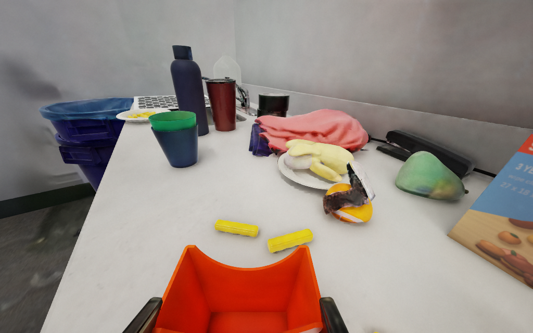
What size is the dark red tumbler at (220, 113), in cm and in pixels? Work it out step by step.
Actual size ~ 14.1 cm
Endpoints: (220, 82), (221, 131)
Size in the image = sqrt((221 - 220)**2 + (131 - 82)**2) = 49 px
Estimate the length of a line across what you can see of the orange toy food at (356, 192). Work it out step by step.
Actual size ~ 6.6 cm
Endpoints: (338, 219), (368, 177)
Size in the image = sqrt((368 - 338)**2 + (219 - 177)**2) = 52 px
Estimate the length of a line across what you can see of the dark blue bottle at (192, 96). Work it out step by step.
Actual size ~ 7.1 cm
Endpoints: (177, 100), (203, 94)
Size in the image = sqrt((203 - 177)**2 + (100 - 94)**2) = 27 px
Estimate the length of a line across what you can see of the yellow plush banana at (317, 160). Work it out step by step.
Actual size ~ 5.7 cm
Endpoints: (314, 173), (322, 143)
Size in the image = sqrt((322 - 314)**2 + (173 - 143)**2) = 31 px
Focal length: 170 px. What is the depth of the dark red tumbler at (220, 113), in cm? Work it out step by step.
Distance = focal length * actual size / size in the image = 170 * 14.1 / 49 = 48.9 cm
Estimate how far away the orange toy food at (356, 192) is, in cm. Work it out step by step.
Distance = focal length * actual size / size in the image = 170 * 6.6 / 52 = 21.6 cm
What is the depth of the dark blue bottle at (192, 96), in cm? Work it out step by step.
Distance = focal length * actual size / size in the image = 170 * 7.1 / 27 = 44.7 cm
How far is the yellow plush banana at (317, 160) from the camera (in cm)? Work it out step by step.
Distance = focal length * actual size / size in the image = 170 * 5.7 / 31 = 31.3 cm
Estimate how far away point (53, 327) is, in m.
0.128
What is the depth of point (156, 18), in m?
1.271
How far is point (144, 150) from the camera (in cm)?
40.7
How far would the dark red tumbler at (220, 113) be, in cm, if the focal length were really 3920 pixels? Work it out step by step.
Distance = focal length * actual size / size in the image = 3920 * 14.1 / 49 = 1128.0 cm
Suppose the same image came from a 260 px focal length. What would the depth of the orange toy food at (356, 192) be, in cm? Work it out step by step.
Distance = focal length * actual size / size in the image = 260 * 6.6 / 52 = 33.0 cm
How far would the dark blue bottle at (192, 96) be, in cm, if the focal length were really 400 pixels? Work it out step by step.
Distance = focal length * actual size / size in the image = 400 * 7.1 / 27 = 105.2 cm
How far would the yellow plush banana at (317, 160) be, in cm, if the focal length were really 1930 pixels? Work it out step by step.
Distance = focal length * actual size / size in the image = 1930 * 5.7 / 31 = 354.9 cm
